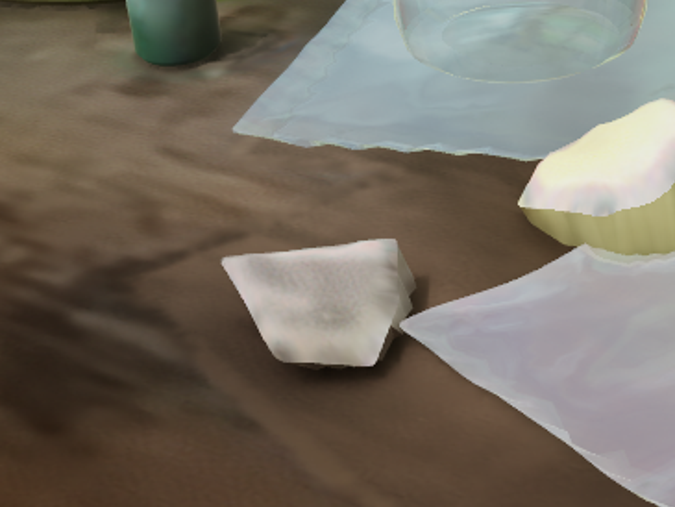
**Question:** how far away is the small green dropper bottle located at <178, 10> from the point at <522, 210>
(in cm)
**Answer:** 13

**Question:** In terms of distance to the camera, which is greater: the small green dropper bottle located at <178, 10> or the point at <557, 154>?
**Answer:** small green dropper bottle located at <178, 10>

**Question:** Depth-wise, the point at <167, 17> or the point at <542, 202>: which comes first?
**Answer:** point at <542, 202>

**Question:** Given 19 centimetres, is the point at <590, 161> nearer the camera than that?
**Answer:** No

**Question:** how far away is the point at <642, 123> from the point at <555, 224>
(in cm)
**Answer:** 3

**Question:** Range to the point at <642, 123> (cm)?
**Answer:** 34

